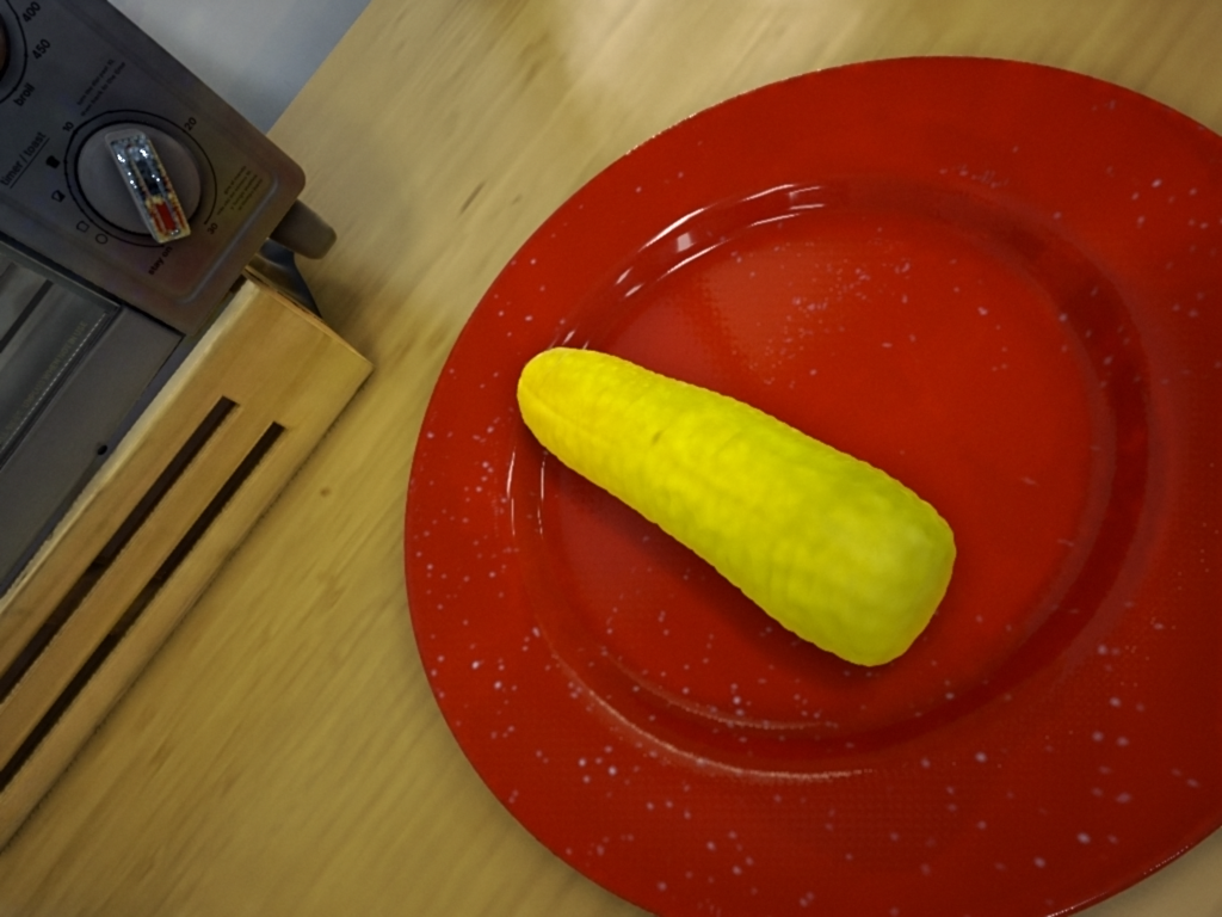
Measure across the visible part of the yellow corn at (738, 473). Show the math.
Real size ≈ 4.2 cm
Edges: (693, 550), (773, 416)
Size in the image = √((773 − 693)² + (550 − 416)²) = 156 px
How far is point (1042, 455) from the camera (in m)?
0.186
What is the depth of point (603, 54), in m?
0.346
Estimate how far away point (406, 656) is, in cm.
25.8
